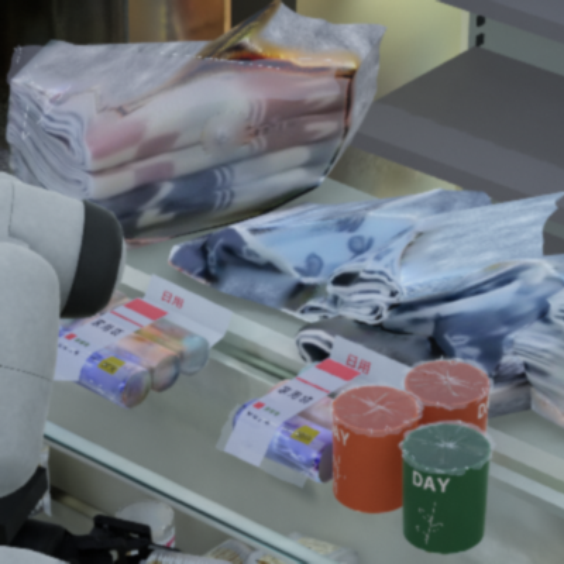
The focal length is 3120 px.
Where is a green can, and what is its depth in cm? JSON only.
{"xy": [450, 468], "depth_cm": 268.6}
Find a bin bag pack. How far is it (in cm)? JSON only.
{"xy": [134, 353], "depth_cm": 294.7}
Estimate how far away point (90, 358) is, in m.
2.932
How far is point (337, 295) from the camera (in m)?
3.049
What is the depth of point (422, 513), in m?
2.715
